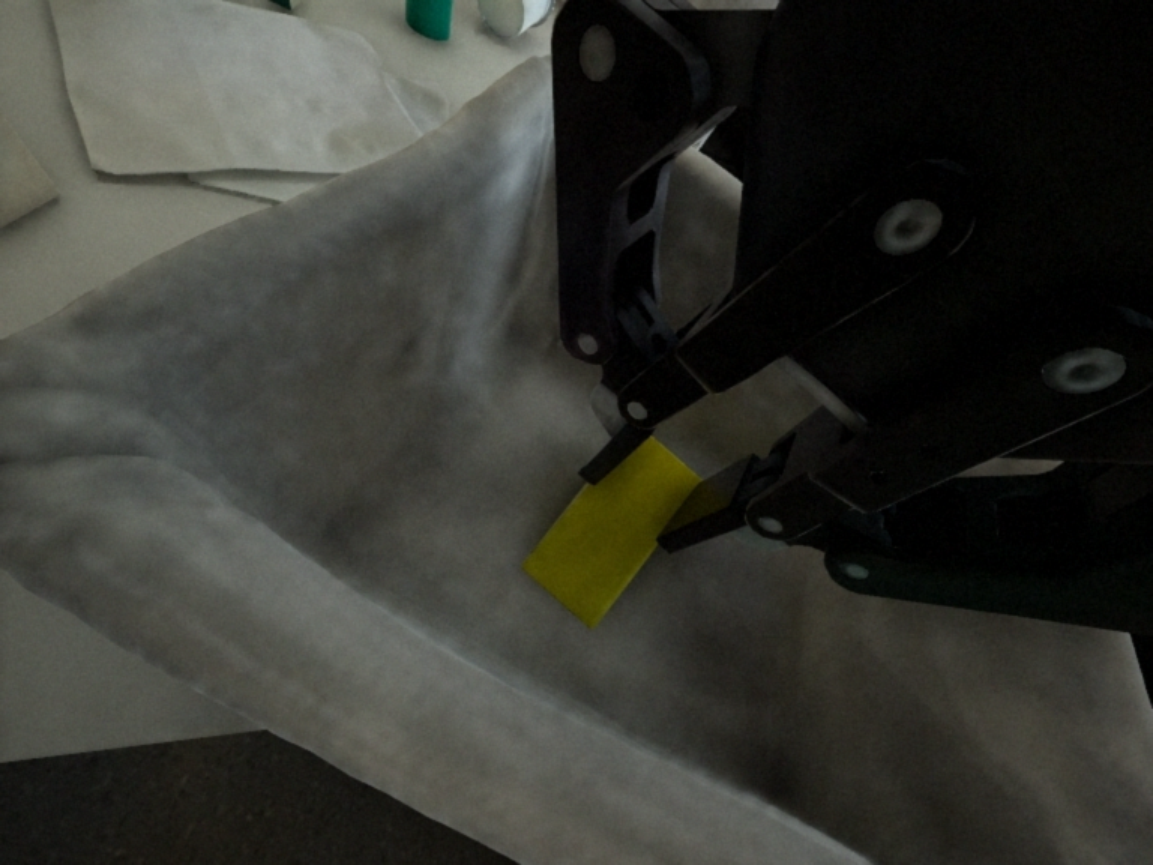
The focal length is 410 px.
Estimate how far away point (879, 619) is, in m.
0.121
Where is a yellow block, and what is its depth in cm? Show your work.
Position in the image: (592, 571)
Edge pixels: (556, 598), (671, 452)
Span in the image = √((671 - 556)² + (598 - 452)²) = 186 px
Real span ≈ 5.9 cm
Depth = focal length · real span / span in the image = 410 · 5.9 / 186 = 13.0 cm
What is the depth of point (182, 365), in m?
0.046
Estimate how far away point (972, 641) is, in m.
0.101
